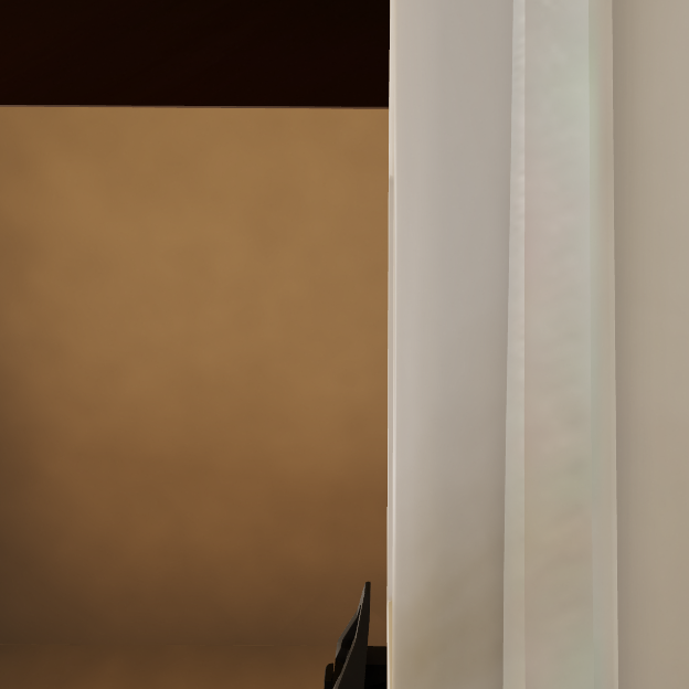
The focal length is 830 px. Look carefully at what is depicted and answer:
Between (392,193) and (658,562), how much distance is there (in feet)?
1.52

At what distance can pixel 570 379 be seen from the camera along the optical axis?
0.324 feet

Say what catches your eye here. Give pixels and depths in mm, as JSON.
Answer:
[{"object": "dark brown panel", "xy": [222, 22], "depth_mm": 1798}, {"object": "lidded container", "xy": [442, 487], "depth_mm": 101}]

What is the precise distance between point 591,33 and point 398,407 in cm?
5.3

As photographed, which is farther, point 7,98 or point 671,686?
point 7,98

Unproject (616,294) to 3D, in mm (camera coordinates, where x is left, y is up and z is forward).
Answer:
(-38, 7, 113)

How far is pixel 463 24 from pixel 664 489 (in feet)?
0.22

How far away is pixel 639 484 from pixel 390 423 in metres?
0.43

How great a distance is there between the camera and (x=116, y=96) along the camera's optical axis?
1.66 m

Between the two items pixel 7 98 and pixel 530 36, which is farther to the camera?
pixel 7 98

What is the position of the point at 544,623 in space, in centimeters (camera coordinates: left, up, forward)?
(-2.4, -3.3, 9.5)

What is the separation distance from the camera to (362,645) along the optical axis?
1.757ft

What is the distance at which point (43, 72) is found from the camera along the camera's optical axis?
171.1 centimetres

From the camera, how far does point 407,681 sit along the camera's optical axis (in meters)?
0.10

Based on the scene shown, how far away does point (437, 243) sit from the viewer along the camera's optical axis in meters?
0.10

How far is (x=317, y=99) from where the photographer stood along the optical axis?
1.63 metres

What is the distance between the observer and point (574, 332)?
3.91 inches
